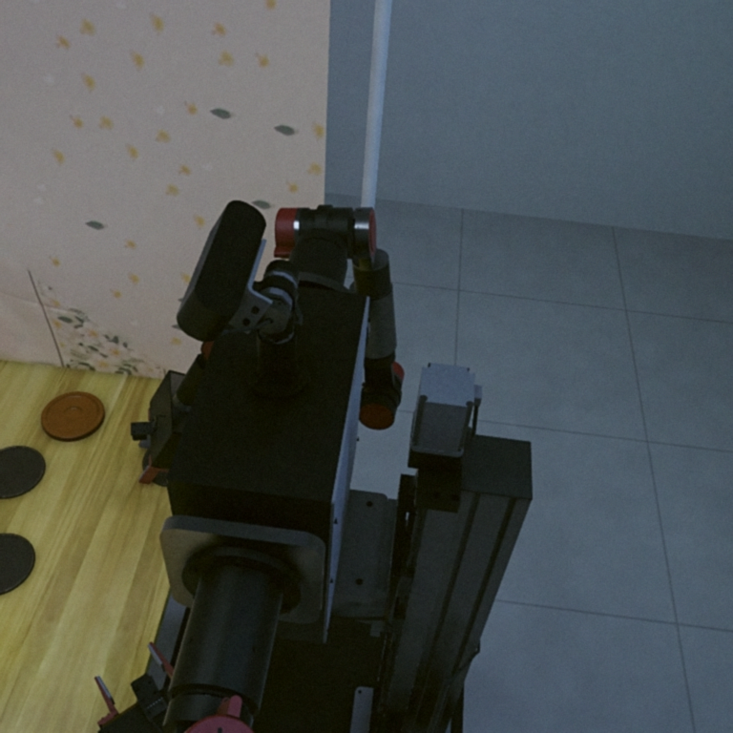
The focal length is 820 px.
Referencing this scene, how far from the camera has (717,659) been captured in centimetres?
205.3

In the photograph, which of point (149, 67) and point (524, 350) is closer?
point (149, 67)

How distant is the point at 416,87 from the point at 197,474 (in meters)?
2.463

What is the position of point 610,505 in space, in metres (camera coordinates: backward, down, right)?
(-2.353, 0.397, 0.697)

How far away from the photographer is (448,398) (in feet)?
2.722

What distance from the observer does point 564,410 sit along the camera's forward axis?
259.0cm

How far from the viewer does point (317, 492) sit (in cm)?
76.9

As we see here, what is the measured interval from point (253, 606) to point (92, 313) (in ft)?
2.848

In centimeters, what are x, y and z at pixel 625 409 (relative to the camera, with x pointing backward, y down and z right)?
(-260.9, 13.8, 82.1)

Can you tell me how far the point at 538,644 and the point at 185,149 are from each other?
1485mm

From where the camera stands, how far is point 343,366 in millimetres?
882

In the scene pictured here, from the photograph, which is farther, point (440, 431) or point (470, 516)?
point (470, 516)

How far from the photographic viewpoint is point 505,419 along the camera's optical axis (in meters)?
2.550

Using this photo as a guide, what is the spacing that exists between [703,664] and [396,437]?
1.010 m

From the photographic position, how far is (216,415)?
0.824 metres

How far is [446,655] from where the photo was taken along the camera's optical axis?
1200 millimetres

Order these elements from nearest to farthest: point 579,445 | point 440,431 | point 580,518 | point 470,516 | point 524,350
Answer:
point 440,431 < point 470,516 < point 580,518 < point 579,445 < point 524,350
